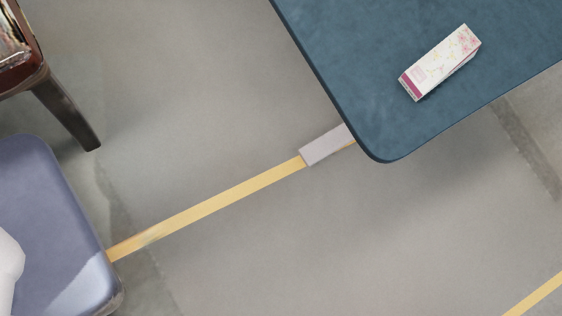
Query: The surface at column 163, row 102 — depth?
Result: From where the picture was taken, the surface at column 163, row 102 is about 1.92 meters away.
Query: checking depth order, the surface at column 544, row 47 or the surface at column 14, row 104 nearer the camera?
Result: Of the surface at column 544, row 47 and the surface at column 14, row 104, the lower depth value goes to the surface at column 544, row 47.
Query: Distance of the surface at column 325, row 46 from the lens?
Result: The z-distance from the camera to the surface at column 325, row 46 is 1.22 meters.
